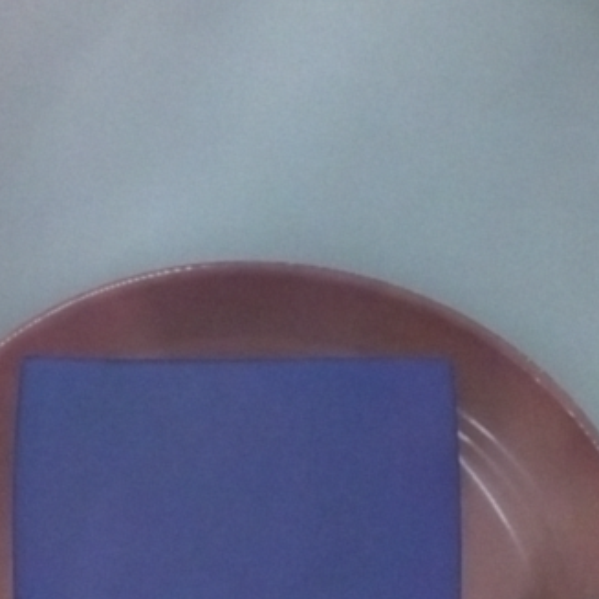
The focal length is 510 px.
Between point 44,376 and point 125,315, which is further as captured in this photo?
point 125,315

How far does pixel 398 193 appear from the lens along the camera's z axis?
0.152m

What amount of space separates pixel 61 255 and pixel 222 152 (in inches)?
2.37

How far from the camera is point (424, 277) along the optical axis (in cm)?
14.2

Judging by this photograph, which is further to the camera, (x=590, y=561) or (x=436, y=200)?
(x=436, y=200)

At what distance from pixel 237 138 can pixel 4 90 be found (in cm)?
10.5

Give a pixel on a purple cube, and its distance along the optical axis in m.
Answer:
(264,590), 0.054 m

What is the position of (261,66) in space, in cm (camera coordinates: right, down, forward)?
(-1.4, -8.5, 17.1)

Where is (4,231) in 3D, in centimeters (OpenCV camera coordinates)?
(-9.7, -2.3, 14.7)

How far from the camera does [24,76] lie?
0.567 feet

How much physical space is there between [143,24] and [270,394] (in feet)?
0.601

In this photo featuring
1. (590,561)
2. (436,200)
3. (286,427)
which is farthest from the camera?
(436,200)

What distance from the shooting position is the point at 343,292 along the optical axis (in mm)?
110

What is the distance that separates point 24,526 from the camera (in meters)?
0.055

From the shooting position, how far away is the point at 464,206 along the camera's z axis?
0.151m

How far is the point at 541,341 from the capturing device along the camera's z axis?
5.35 inches

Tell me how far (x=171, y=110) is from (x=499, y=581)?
17.6 centimetres

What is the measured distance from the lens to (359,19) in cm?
18.2
